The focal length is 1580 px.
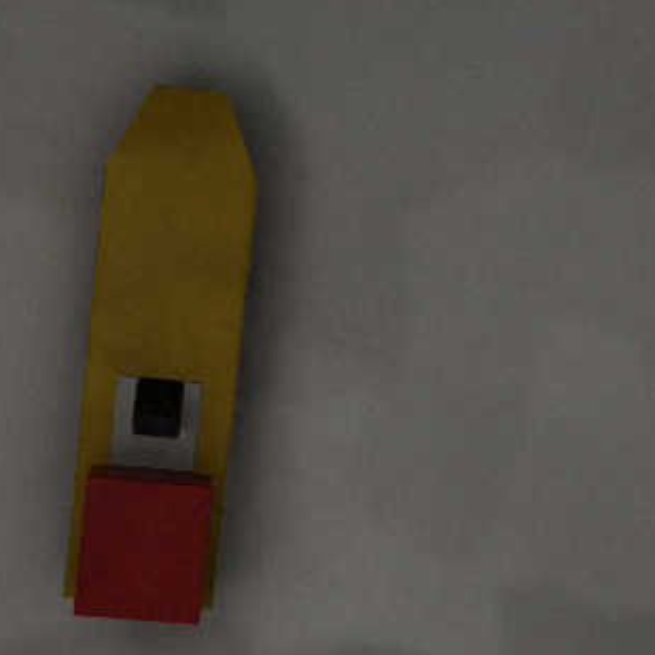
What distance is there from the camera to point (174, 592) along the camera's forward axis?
16.4 centimetres

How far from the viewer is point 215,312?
0.168 meters

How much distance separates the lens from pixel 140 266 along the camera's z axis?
0.166 meters

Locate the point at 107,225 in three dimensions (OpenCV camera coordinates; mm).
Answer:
(-23, -11, 166)

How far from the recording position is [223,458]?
0.555 ft

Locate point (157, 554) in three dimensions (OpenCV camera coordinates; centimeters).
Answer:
(-1.7, 2.3, 16.3)

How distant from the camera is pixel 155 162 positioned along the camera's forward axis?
0.543 ft

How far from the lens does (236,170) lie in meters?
0.166

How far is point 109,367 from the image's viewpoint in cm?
16.7

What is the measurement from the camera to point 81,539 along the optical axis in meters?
0.162

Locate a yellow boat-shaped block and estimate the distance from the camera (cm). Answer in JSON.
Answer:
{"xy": [155, 410], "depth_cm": 16.4}
